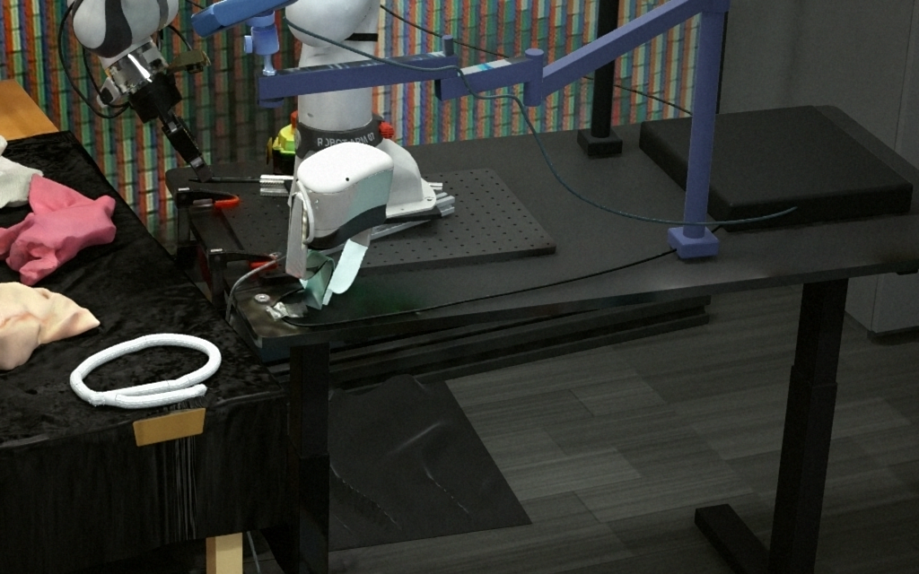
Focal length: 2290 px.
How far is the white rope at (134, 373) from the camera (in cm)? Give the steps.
Real size: about 20.2 cm
Edge pixels: (70, 384), (220, 359)
Size in pixels = sqrt((220 - 70)^2 + (384 - 359)^2) = 152 px
Depth = focal length * real size / size in pixels = 2290 * 20.2 / 152 = 304.3 cm
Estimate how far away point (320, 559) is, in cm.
366.0
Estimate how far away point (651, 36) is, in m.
3.111
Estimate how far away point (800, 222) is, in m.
3.549
